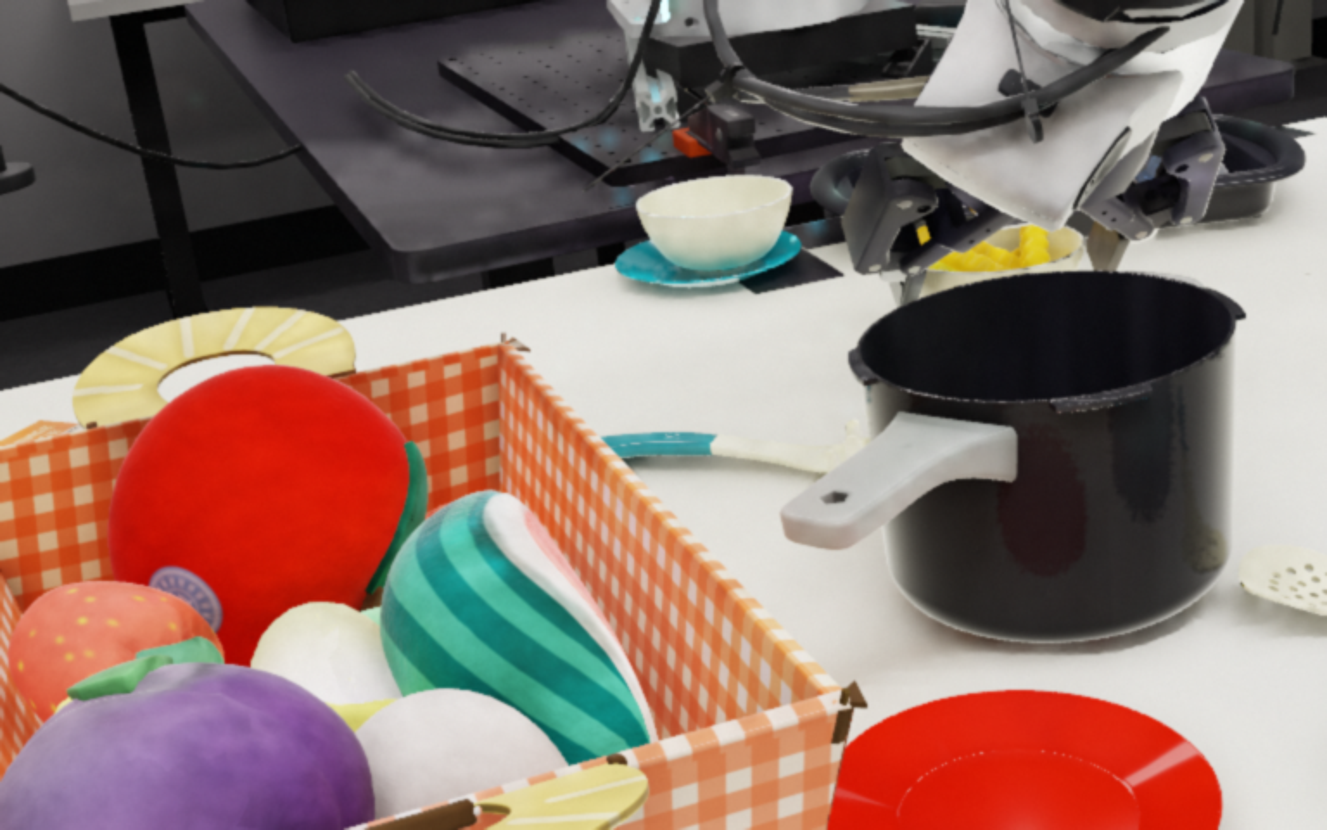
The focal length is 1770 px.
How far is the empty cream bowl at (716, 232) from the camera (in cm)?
91.0
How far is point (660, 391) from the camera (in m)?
0.782
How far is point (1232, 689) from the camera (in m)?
0.500
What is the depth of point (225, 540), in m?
0.461
